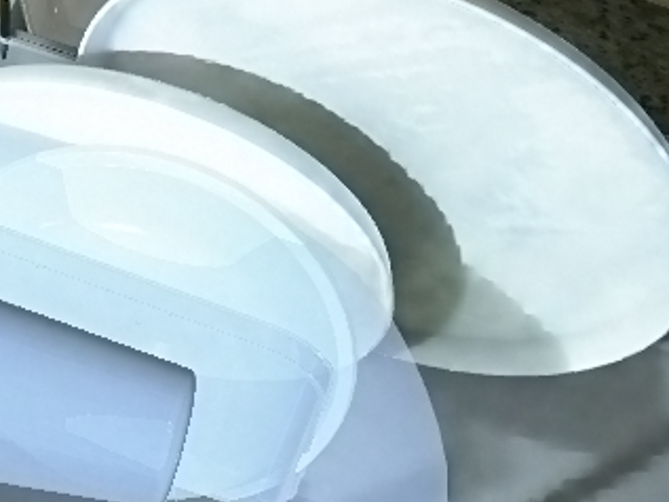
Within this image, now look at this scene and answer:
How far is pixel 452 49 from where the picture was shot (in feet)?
2.92

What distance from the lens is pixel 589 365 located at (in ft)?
3.33

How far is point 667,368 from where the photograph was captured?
3.648 ft

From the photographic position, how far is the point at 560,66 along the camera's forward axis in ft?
2.87

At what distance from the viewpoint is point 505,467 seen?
108.2 centimetres

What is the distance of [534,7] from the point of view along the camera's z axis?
42.54 inches
